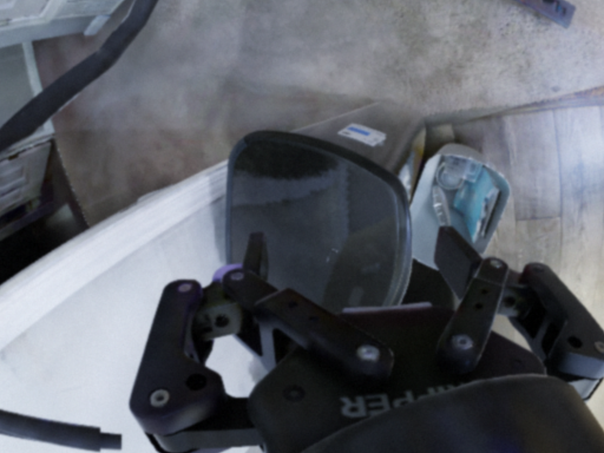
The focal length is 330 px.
Compute the depth of the clear plastic trash at pixel [441, 202] in camera coordinates. It's about 89.1 cm away.
What distance separates the light blue wrapper at pixel [486, 191] from the camera? The camera is 70.3 cm from the light blue wrapper at pixel [486, 191].
Does the gap between the lens and the spot at pixel [105, 230] exceed 82 cm? No.
Does the spot at pixel [288, 329] appear closer to the camera than the spot at pixel [136, 339] in this picture? Yes.
From where this photo was taken, how far away is the spot at pixel [126, 169]? Roughly 162.8 cm from the viewpoint.
depth check: the spot at pixel [329, 135] vs the spot at pixel [470, 212], which is farther The spot at pixel [470, 212].
please estimate depth for the spot at pixel [453, 113] I'd estimate 85.1 cm.
